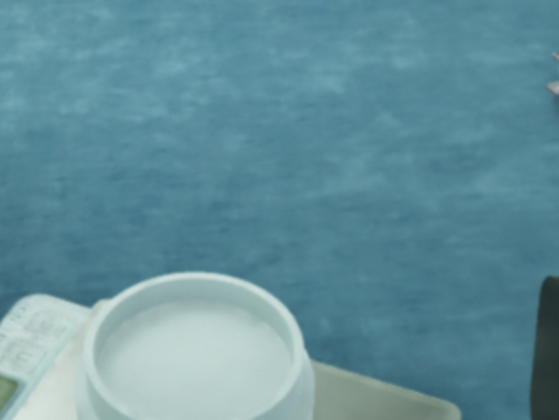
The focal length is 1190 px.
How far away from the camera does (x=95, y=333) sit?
9.34 inches

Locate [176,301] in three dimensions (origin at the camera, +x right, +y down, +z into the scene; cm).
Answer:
(-2.2, 2.0, 25.5)

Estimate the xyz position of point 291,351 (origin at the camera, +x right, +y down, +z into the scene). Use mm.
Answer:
(3, 29, 241)

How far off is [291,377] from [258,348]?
0.66 inches

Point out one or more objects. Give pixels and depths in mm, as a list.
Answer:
- white round tub (148, 400): 233 mm

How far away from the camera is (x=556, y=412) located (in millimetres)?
142

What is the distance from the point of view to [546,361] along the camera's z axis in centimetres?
14.6

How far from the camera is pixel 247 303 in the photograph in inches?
9.91

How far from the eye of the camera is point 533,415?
0.15 meters

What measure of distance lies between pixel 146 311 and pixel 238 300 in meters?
0.02

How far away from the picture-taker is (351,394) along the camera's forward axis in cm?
29.3

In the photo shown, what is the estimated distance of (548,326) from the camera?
145mm

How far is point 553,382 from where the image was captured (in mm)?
143
